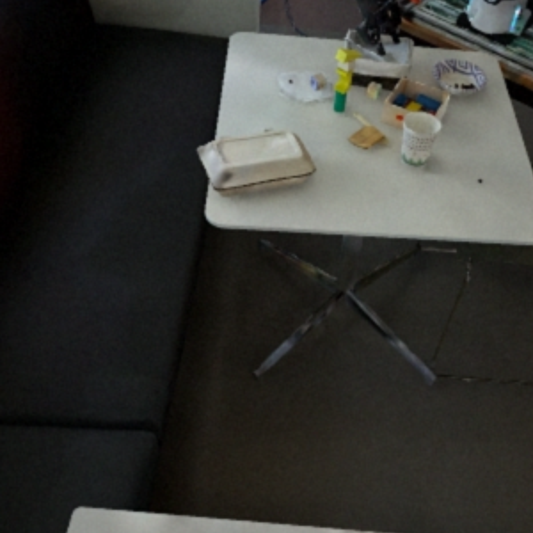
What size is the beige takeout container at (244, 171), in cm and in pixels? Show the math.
Actual size ≈ 22.8 cm
Opposite edges: (205, 170), (307, 151)
Size in pixels = √((307 - 205)² + (170 - 151)²) = 104 px
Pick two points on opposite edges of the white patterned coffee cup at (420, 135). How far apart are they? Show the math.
Actual size ≈ 13.1 cm
Opposite edges: (419, 168), (422, 112)
Size in pixels = √((422 - 419)² + (168 - 112)²) = 56 px
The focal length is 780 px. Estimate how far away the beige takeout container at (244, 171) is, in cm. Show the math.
Distance from the camera = focal length · actual size / size in pixels = 780 · 22.8 / 104 = 171.0 cm
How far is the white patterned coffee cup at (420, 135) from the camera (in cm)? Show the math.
Distance from the camera = focal length · actual size / size in pixels = 780 · 13.1 / 56 = 182.5 cm
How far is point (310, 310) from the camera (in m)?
2.429
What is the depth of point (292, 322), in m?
2.386
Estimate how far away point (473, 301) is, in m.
2.540
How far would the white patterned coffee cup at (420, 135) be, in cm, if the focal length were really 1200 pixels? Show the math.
Distance from the camera = focal length · actual size / size in pixels = 1200 · 13.1 / 56 = 280.7 cm
